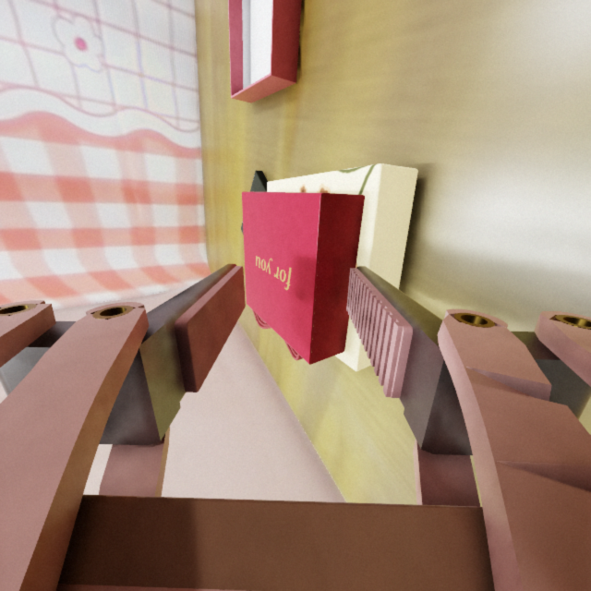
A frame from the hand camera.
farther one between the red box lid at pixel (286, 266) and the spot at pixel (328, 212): red box lid at pixel (286, 266)
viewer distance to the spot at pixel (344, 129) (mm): 152
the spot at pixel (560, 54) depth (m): 0.076
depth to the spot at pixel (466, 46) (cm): 9.4
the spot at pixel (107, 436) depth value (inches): 1.9
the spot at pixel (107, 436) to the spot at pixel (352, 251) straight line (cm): 10.4
